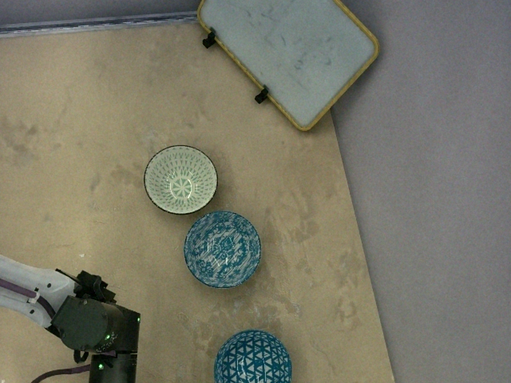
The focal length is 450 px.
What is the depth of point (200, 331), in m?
0.725
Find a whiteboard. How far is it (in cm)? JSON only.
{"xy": [306, 75], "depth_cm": 76.4}
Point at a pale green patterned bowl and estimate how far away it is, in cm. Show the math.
Location: (174, 173)
Opposite edges: (143, 179), (217, 179)
Apparent span = 217 - 143 = 74 px
Actual span ≈ 11.8 cm
Distance = focal length * actual span / apparent span = 450 * 11.8 / 74 = 71.8 cm
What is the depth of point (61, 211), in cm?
74.0
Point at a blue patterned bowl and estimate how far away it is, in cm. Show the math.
Location: (221, 239)
Opposite edges: (187, 267), (257, 232)
Apparent span = sqrt((257 - 187)^2 + (267 - 232)^2) = 78 px
Actual span ≈ 11.9 cm
Distance = focal length * actual span / apparent span = 450 * 11.9 / 78 = 68.7 cm
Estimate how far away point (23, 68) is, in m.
0.790
